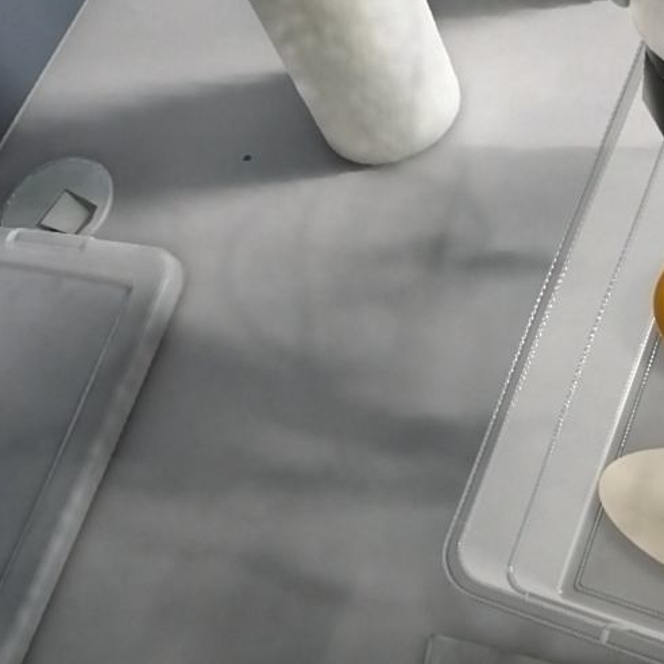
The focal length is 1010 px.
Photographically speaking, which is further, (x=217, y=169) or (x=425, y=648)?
(x=217, y=169)

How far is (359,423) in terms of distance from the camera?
1.805ft

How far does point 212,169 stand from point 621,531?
1.179ft

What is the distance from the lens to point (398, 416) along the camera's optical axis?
0.544m

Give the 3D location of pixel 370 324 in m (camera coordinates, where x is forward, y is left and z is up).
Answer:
(0.576, -0.023, 0.004)

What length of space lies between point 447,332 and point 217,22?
1.064 ft

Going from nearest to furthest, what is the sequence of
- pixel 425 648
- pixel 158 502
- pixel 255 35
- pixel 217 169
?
pixel 425 648 → pixel 158 502 → pixel 217 169 → pixel 255 35

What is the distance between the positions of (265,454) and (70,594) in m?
0.126

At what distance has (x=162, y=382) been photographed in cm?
60.9

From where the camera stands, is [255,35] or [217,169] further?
[255,35]

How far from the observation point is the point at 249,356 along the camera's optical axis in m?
0.595

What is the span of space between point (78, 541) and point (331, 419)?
0.155 metres

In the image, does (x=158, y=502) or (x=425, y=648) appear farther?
(x=158, y=502)

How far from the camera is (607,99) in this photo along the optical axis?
1.933 feet

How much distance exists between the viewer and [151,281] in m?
0.625

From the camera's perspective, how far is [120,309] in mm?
629

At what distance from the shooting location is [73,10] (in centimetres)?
79.1

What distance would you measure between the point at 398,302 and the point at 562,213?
107 mm

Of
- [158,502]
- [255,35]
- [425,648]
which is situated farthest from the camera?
[255,35]

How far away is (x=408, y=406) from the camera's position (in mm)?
544

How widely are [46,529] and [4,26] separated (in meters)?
0.370

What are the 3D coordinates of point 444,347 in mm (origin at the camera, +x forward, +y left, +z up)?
(553, -62, -8)

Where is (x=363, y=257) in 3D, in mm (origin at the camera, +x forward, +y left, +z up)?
(599, -19, 45)
